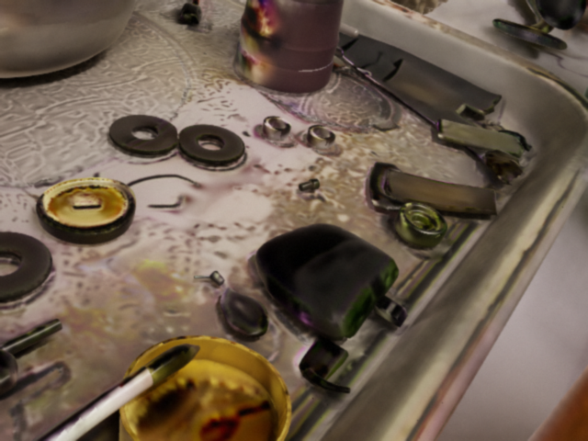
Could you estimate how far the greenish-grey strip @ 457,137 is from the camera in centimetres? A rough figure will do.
27cm.
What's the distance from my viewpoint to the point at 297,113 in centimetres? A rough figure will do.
26cm.
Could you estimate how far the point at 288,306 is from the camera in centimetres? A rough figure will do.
17cm.
